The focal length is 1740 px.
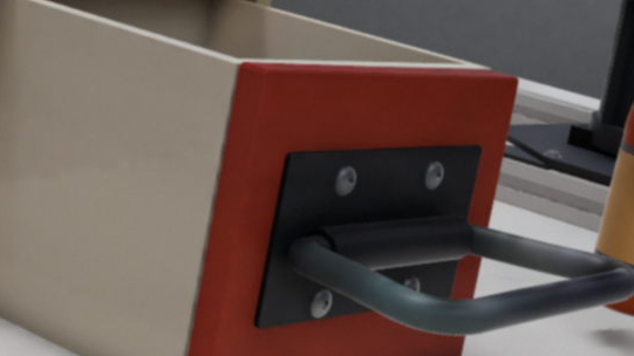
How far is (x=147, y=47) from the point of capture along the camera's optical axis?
443mm

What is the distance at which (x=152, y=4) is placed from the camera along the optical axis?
551 millimetres

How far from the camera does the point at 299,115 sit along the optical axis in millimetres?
433

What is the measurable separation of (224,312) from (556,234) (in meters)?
0.33

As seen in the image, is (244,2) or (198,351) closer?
(198,351)

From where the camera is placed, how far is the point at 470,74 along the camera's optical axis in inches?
19.34

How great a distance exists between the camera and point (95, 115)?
0.46 meters

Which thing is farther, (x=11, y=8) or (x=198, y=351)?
(x=11, y=8)

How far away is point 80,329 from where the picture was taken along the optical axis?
0.46m

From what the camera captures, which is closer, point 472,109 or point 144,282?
point 144,282

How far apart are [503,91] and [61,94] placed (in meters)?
0.13

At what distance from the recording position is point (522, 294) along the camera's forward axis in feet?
1.39

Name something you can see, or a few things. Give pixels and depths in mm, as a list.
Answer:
- drawer [191, 149]: 434 mm

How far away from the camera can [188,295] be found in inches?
17.21

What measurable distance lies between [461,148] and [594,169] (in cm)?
28.6

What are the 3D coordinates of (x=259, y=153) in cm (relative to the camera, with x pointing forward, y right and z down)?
(42.6, -1.4, -0.6)

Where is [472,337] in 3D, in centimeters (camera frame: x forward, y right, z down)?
(55.5, 5.0, 5.1)

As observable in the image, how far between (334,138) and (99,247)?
6.9cm
